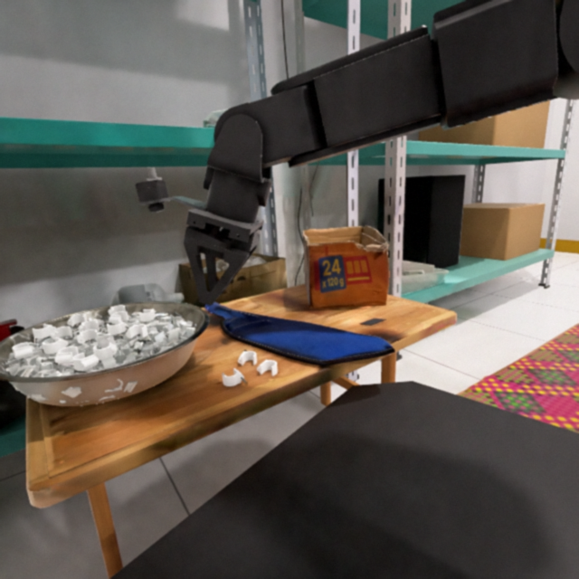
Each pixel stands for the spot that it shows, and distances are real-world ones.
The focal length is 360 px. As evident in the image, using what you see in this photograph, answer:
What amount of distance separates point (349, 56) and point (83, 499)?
0.801 metres

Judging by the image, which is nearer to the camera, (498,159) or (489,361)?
(489,361)

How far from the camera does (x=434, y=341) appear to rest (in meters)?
1.243

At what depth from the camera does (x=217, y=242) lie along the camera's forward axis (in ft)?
1.215

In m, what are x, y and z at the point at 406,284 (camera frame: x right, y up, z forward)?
(0.367, 0.016, 1.137)

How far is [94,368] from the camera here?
395 millimetres

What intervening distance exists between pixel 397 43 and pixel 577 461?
0.427 meters

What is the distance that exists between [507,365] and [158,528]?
0.970m

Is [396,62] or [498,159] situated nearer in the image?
[396,62]

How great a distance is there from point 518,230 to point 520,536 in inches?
62.10

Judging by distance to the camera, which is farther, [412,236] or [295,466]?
[412,236]

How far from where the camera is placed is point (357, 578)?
0.261m

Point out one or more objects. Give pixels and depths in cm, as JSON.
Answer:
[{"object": "blue cloth", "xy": [334, 350], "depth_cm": 47.9}, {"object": "open cardboard box", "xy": [353, 251], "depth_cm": 64.2}]

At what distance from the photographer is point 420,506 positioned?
317mm

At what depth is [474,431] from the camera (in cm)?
40.9

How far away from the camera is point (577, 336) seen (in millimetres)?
1217

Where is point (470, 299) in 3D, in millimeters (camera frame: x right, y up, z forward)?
(828, -48, 1656)

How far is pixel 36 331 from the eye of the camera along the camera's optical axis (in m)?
0.461
